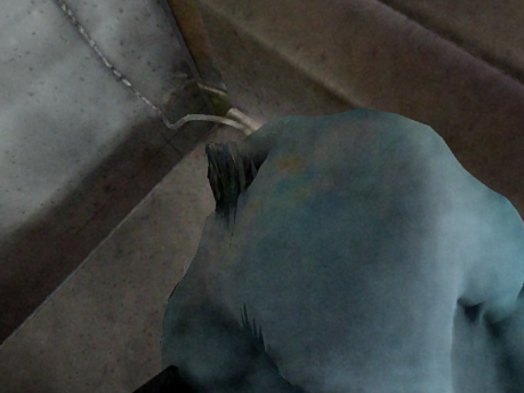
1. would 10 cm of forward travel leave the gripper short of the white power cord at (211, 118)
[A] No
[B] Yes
B
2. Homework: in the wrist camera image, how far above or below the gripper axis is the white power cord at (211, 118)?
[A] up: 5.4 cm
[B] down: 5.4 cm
A
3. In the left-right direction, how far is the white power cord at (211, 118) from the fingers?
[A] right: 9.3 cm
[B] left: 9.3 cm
B
